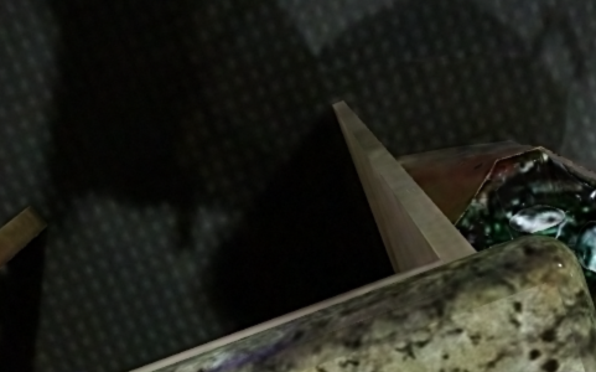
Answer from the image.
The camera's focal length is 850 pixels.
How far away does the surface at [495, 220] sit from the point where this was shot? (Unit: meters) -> 1.123 meters
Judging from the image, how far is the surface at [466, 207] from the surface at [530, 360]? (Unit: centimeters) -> 69.4 centimeters
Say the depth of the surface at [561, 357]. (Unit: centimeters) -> 35.3 centimeters
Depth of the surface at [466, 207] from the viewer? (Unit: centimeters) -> 103.6 centimeters
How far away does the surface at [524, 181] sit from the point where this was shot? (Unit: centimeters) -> 112.9 centimeters
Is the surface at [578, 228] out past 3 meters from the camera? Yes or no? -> no
